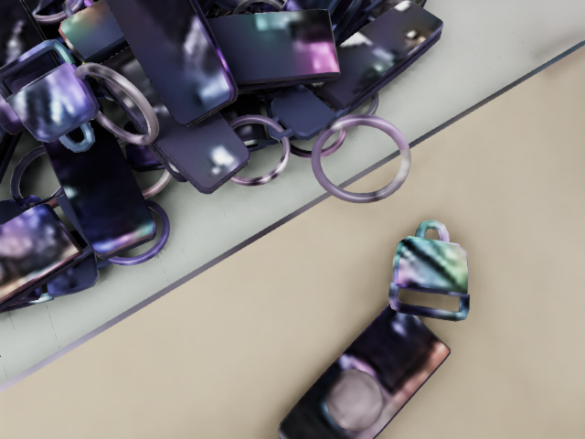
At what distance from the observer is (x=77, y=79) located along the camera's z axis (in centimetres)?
10.4

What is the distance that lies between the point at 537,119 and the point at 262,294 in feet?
0.341

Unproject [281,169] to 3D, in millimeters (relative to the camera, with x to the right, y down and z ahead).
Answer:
(-3, -15, 130)

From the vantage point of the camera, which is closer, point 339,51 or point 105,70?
point 105,70

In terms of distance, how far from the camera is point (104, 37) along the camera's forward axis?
119 mm

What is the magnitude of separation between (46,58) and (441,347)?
0.125 metres

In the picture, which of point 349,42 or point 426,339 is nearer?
point 426,339

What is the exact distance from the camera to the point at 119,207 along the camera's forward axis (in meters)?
0.122

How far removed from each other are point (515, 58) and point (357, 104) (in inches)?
2.60

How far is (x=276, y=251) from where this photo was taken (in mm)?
128

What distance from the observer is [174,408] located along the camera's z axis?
0.115 m

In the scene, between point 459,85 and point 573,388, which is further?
point 459,85

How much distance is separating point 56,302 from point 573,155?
0.552 feet

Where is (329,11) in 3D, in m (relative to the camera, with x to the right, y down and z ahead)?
(0.011, -0.061, 0.126)

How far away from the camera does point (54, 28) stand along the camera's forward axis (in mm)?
122

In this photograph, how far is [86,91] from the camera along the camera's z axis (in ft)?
0.344

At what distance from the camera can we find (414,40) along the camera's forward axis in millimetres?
137

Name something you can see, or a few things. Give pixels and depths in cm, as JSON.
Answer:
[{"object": "dark strap clip", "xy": [196, 70], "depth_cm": 10.5}]
